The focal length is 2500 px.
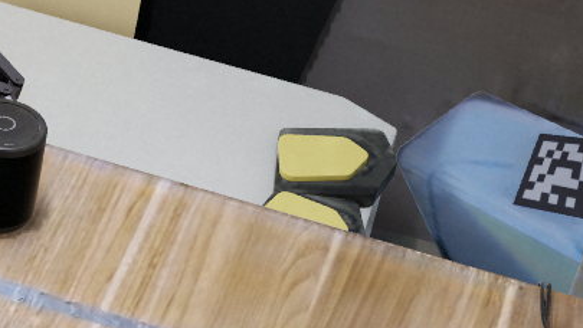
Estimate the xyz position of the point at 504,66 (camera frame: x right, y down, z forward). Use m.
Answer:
(0.310, -0.141, 3.650)

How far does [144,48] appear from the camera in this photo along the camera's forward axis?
3554 mm

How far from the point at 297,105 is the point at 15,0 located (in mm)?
448

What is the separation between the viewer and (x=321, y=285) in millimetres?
2306

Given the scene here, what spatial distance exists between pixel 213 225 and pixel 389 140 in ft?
3.812

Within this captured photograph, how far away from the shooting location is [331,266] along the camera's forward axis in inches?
91.78

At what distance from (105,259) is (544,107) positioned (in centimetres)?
150.8

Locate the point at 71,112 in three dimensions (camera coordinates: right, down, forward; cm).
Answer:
(-29.9, -6.9, 339.6)

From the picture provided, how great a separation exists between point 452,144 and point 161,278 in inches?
45.49

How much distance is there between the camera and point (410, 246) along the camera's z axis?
12.578ft

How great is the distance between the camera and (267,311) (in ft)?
7.420

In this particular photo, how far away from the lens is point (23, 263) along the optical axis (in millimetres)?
2249

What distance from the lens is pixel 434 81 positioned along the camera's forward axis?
368.9 cm

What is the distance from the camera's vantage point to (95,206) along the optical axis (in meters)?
2.336
